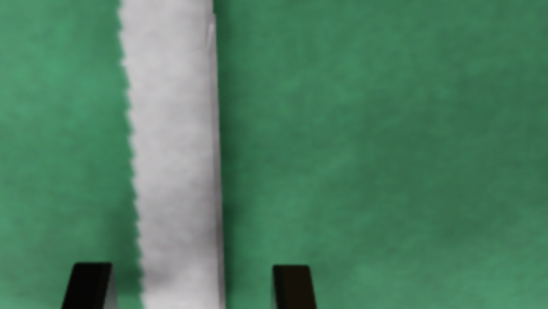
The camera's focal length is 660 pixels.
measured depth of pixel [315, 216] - 13 centimeters
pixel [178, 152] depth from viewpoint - 12 centimeters
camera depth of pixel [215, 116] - 11 centimeters
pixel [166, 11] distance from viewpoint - 10 centimeters
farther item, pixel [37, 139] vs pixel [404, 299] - pixel [404, 299]
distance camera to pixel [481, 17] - 11 centimeters
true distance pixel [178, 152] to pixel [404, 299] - 6 centimeters
